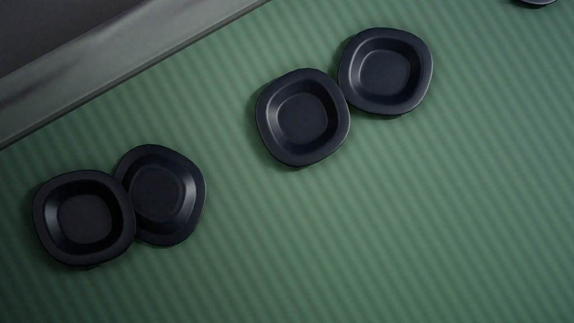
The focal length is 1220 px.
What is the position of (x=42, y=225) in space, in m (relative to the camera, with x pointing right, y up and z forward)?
(-0.154, -0.040, 0.770)

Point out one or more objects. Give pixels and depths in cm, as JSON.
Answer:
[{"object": "black rounded disc", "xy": [285, 125], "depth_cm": 80.8}]

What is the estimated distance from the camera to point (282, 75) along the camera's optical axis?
0.811 meters

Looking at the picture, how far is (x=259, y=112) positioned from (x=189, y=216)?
83 mm

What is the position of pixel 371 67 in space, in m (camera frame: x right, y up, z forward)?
(0.057, 0.063, 0.824)

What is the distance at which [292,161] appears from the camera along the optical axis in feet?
2.615

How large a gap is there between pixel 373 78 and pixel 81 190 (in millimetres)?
208

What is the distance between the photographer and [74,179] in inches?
30.62

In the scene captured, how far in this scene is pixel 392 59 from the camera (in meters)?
0.827

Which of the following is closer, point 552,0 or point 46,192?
point 46,192

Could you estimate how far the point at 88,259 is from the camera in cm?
76.7

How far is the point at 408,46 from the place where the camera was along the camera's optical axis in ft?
2.711

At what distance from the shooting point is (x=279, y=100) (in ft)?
2.658

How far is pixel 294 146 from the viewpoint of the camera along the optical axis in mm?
804

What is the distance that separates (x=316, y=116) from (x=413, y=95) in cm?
6.7

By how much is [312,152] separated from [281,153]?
0.021 metres
